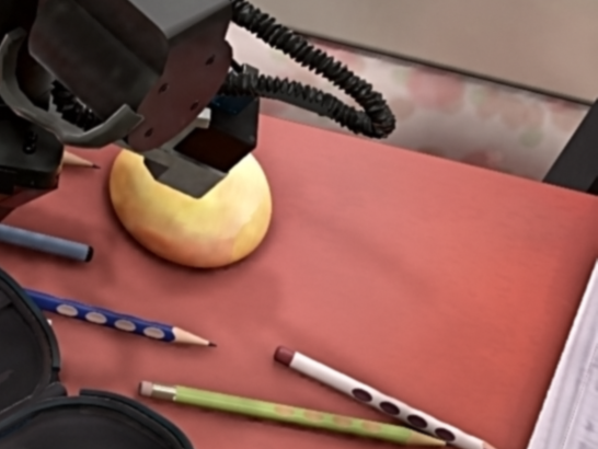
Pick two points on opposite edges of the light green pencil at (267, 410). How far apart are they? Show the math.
Physical size ~ 14.5 cm
Endpoints: (138, 387), (451, 444)
Apparent size = sqrt((451 - 138)**2 + (444 - 387)**2) = 318 px
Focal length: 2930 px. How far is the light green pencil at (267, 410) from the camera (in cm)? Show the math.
Depth = focal length * physical size / apparent size = 2930 * 14.5 / 318 = 133.6 cm
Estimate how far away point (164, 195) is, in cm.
133.2
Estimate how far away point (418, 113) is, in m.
1.908
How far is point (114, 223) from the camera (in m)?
1.353
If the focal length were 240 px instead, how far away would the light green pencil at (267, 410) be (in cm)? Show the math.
Depth = focal length * physical size / apparent size = 240 * 14.5 / 318 = 10.9 cm
